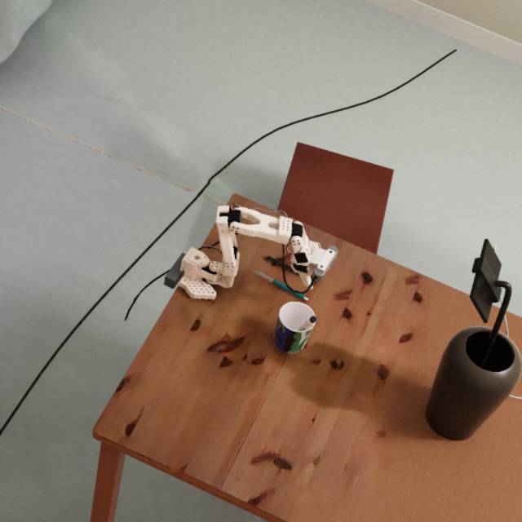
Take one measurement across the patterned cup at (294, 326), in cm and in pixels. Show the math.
Actual size ~ 11.5 cm
Endpoints: (288, 353), (300, 302)
Apparent size = sqrt((300 - 288)**2 + (353 - 302)**2) = 52 px
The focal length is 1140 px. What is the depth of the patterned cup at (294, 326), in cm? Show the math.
Depth = focal length * actual size / apparent size = 1140 * 11.5 / 52 = 252.1 cm
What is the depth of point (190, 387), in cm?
242.4
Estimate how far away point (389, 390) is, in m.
2.512
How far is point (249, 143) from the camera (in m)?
3.997
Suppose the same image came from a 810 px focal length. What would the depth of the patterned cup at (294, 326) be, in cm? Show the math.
Depth = focal length * actual size / apparent size = 810 * 11.5 / 52 = 179.1 cm
